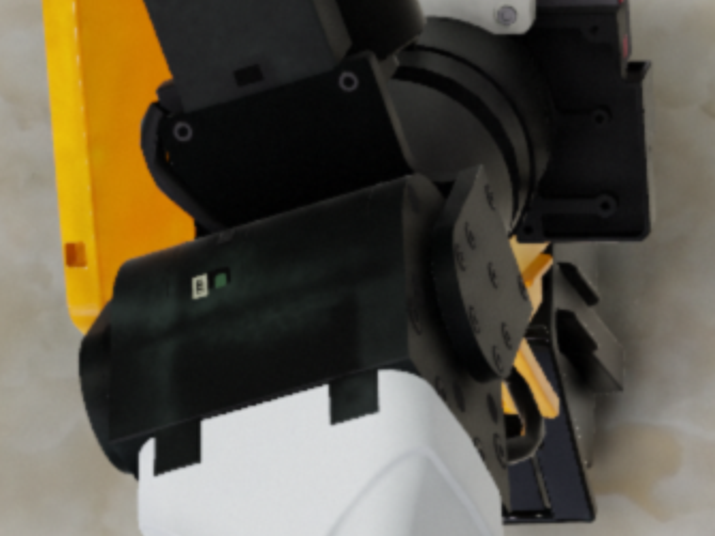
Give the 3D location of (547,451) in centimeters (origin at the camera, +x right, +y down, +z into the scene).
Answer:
(5.6, 5.4, 107.5)

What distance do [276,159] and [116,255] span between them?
0.21 metres

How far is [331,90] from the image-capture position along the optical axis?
30.80 inches

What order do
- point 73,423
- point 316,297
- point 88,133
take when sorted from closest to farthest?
1. point 316,297
2. point 88,133
3. point 73,423

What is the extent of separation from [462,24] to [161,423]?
7.66 inches

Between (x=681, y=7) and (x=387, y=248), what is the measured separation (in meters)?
0.45

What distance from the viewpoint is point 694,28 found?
3.809 ft

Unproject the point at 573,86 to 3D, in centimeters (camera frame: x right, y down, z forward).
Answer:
(5.3, -4.5, 90.4)

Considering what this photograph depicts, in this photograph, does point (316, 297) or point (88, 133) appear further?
point (88, 133)

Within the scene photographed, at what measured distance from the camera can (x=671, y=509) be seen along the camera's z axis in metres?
1.11

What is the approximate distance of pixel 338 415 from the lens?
0.72 m

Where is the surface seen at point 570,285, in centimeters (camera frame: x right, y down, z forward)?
(6.3, 0.5, 107.9)

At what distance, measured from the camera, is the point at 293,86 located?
2.571 feet

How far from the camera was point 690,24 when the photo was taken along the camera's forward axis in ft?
3.81

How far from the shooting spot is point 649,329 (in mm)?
1130

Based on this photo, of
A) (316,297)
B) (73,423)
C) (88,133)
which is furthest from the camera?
(73,423)

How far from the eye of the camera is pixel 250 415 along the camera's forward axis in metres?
0.72

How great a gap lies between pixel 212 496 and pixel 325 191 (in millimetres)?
98

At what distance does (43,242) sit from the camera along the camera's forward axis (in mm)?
1220

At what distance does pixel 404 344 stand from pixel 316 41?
8.8 centimetres

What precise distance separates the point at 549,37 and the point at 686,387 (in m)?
0.24
